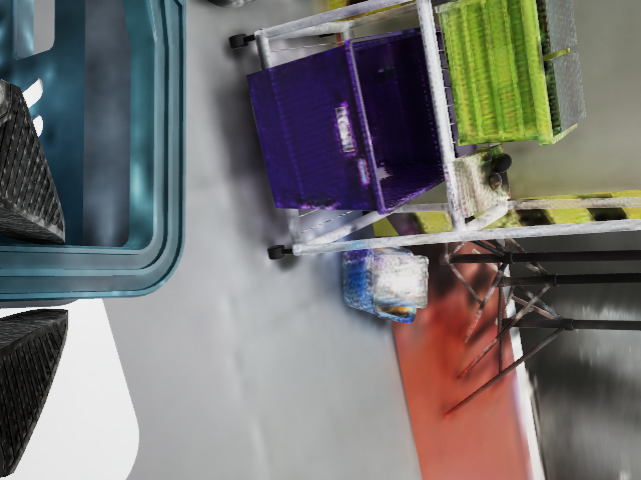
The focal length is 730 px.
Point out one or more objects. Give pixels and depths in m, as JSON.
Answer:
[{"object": "blue white container", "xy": [396, 276], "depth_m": 2.010}, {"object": "green crate", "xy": [525, 46], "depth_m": 1.458}]

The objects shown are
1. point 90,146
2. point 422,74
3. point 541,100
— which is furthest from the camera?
point 422,74

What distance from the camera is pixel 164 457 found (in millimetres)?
1508

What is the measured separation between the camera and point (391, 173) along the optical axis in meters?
1.825

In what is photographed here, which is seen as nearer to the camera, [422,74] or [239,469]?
[239,469]

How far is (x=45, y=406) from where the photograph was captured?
455 millimetres

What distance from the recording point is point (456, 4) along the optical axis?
4.943ft

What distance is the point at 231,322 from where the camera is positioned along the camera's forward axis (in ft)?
5.504

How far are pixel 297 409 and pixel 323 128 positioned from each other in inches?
29.41

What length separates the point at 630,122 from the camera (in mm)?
1673

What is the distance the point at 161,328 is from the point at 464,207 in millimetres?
687

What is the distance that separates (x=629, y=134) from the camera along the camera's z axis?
1.681m

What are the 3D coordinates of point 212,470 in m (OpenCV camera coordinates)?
(-0.238, 0.509, 1.612)

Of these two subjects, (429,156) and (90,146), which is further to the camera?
(429,156)

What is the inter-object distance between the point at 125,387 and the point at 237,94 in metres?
1.302

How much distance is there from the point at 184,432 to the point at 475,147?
0.955 m

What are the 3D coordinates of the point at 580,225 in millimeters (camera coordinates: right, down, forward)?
(512, -29, 1439)

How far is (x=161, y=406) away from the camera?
4.945 ft
